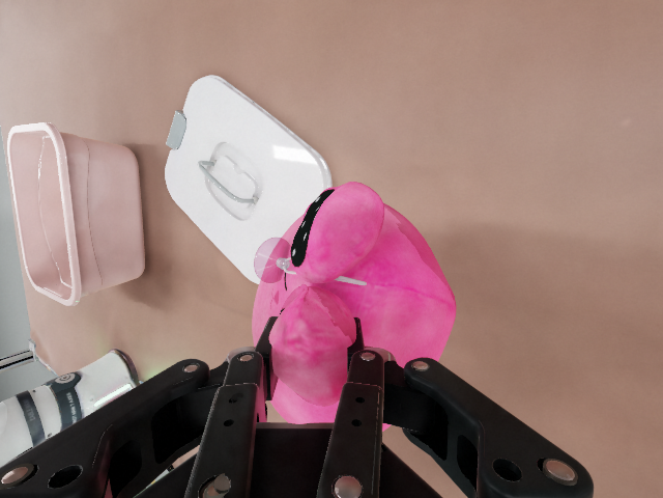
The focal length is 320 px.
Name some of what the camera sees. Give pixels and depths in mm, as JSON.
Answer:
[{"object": "light pink box", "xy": [102, 249], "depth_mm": 605}]

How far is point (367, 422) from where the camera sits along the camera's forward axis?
7.9 cm

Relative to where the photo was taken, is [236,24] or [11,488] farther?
[236,24]

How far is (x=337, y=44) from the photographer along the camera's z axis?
0.400 metres

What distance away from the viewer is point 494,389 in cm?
36.6

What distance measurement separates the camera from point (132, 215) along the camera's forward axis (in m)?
0.648

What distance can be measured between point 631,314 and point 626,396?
0.083 metres

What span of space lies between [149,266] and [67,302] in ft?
0.502

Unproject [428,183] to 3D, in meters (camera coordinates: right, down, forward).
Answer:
(0.113, -0.077, 0.369)

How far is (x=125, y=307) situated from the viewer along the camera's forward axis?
0.776m

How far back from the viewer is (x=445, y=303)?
0.195 metres

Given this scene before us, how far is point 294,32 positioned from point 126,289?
679 mm

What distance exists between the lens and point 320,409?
0.181m

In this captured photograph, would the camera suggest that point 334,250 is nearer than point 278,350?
No

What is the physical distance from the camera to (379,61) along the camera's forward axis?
37.7 centimetres

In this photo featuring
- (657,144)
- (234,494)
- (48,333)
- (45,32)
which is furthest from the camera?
(48,333)

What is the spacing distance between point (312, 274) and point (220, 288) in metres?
0.475

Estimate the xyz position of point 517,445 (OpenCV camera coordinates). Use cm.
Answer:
(4.5, 4.8, 7.6)
